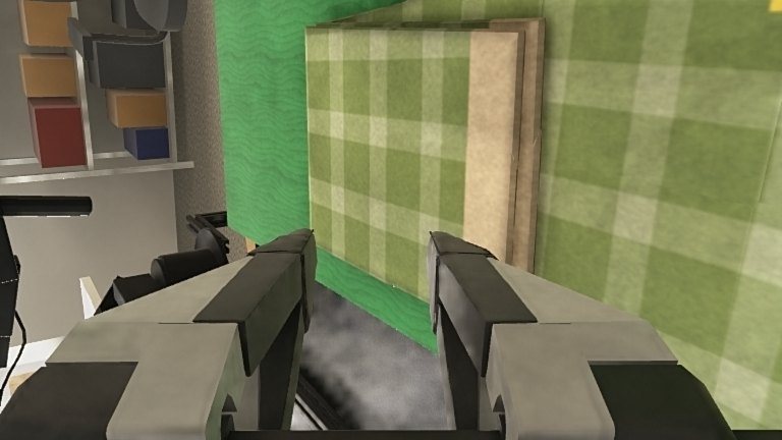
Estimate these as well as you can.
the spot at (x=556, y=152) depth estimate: 20.8cm.
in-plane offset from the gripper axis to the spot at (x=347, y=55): Left by 1.4cm and up by 1.2cm.
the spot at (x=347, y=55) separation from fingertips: 15.6cm.
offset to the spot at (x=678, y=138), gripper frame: Right by 8.9cm, up by 2.3cm and forward by 1.7cm.
